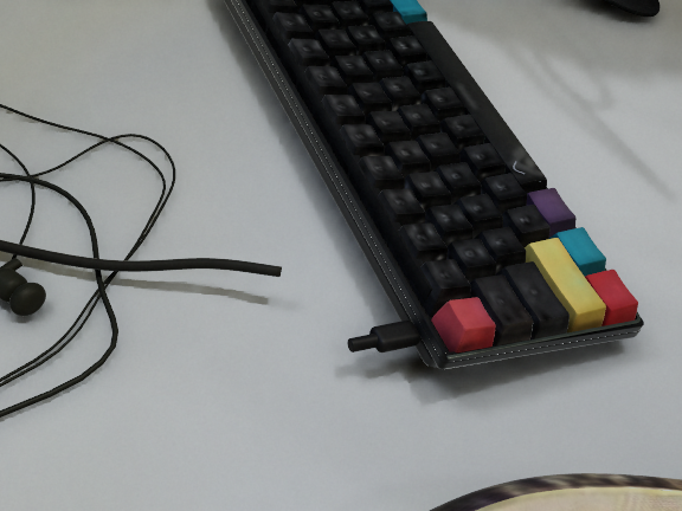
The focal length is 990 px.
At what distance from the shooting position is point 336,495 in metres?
0.34

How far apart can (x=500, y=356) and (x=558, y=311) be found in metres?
0.03

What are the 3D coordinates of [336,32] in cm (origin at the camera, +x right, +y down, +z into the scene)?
(-0.2, -10.4, 46.4)

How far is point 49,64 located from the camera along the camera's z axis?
1.475 feet

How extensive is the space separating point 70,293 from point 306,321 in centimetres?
9.1

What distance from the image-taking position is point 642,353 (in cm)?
42.6

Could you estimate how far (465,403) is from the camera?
15.15 inches

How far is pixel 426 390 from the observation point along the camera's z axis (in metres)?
0.38

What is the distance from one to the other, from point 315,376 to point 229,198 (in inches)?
3.69

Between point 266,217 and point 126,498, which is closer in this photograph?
point 126,498

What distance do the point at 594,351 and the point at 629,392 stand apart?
0.071 ft

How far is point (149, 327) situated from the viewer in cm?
37.1

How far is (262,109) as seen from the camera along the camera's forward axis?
1.531 feet

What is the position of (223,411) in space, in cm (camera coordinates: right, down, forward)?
(-4.2, 5.6, 35.5)

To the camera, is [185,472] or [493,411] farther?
[493,411]

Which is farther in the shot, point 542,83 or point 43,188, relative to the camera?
point 542,83

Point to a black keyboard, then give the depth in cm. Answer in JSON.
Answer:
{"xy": [450, 198], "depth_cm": 41.2}

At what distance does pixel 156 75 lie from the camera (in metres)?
0.46
